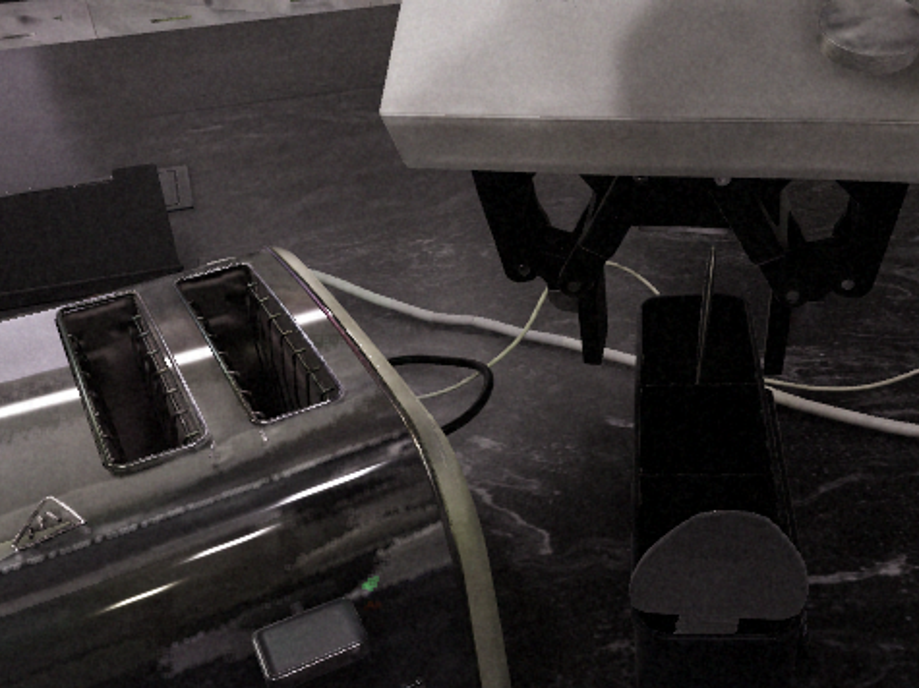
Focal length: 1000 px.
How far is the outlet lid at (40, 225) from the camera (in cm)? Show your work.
Real size: about 7.5 cm
Edge pixels: (36, 193), (50, 283)
Size in pixels = sqrt((50 - 36)^2 + (283 - 193)^2) = 91 px
Depth = focal length * real size / size in pixels = 1000 * 7.5 / 91 = 82.4 cm
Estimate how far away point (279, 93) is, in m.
1.289
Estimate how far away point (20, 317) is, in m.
0.433
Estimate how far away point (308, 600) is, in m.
0.335
